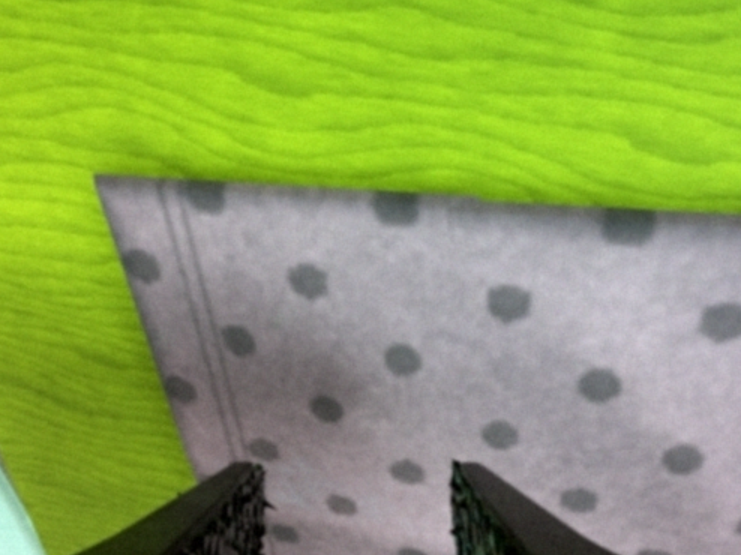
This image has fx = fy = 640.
gripper-frame offset to pixel (x=176, y=153)? Round it. Answer: 3 cm left, 5 cm up, 3 cm forward.
gripper-frame offset to pixel (x=287, y=354)? Round it. Answer: 2 cm left, 0 cm up, 4 cm forward.
